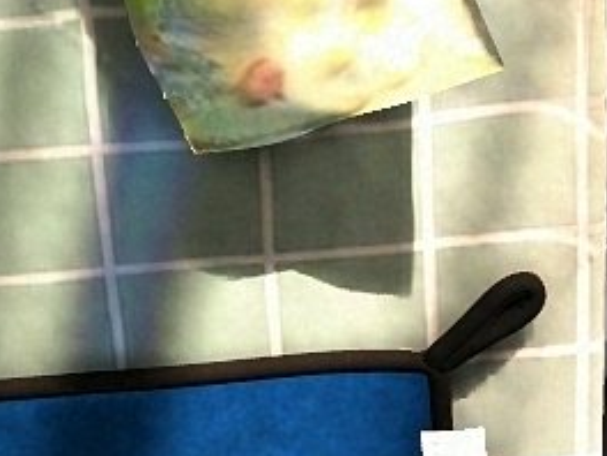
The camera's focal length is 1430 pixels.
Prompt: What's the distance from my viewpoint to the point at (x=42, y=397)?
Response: 43 centimetres

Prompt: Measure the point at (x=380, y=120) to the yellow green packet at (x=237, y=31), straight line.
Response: 6 centimetres

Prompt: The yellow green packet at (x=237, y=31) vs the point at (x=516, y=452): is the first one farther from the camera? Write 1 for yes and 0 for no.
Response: 0

